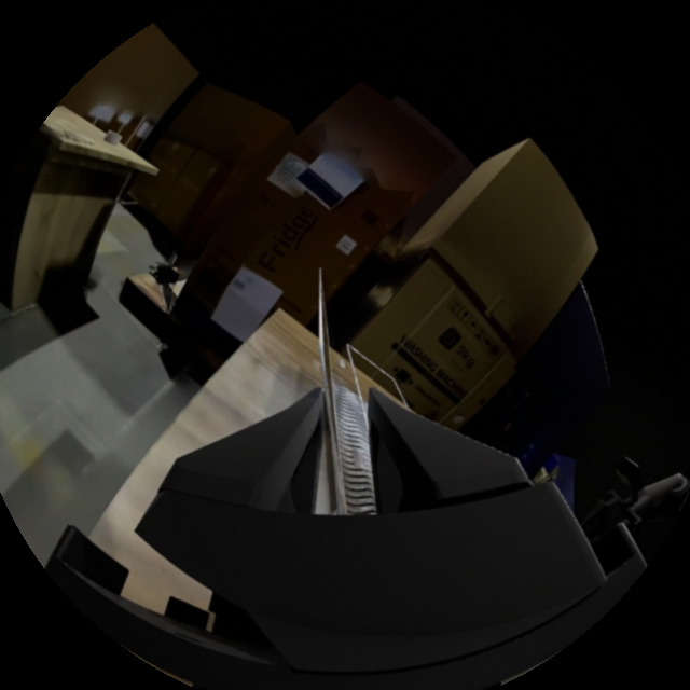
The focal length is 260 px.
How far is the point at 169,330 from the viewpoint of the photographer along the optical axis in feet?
3.571

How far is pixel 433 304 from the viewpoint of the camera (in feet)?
3.569

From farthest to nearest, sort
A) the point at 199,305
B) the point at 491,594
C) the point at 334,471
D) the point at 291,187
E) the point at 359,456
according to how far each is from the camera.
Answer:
1. the point at 199,305
2. the point at 291,187
3. the point at 334,471
4. the point at 359,456
5. the point at 491,594

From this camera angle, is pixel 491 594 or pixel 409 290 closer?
pixel 491 594

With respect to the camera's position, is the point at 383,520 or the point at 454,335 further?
the point at 454,335

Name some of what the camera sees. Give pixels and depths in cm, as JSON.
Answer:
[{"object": "brown carton", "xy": [372, 171], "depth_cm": 88.5}]

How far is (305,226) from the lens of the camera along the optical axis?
3.144ft

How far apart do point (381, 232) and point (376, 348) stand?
0.510 m

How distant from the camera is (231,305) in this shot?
1.044 metres

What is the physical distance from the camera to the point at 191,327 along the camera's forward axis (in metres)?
1.082

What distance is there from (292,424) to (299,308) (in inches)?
40.91

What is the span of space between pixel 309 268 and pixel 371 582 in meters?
1.062

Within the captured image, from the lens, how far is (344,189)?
0.909 meters

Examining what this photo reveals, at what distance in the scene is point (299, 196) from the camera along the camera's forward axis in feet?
3.002

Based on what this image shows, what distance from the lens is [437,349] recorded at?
116.2 centimetres

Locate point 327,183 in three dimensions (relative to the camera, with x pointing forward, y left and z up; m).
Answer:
(0.899, 0.072, 0.648)

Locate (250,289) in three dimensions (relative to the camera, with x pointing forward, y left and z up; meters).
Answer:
(1.026, 0.399, 0.235)

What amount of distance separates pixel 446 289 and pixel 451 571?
1.162 metres
